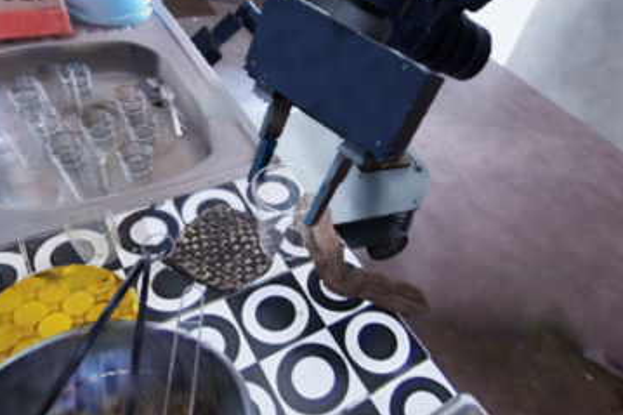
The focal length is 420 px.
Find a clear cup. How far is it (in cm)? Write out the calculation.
Pixel: (285, 190)
Endpoints: (269, 254), (291, 163)
Apparent size = sqrt((291 - 269)^2 + (254 - 163)^2) = 94 px
True size ≈ 10.1 cm
Distance = focal length * true size / apparent size = 420 * 10.1 / 94 = 45.1 cm
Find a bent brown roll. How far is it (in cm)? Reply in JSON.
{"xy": [373, 289], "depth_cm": 56.8}
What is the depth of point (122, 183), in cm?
74.4
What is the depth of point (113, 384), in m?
0.441
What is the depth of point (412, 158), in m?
1.432
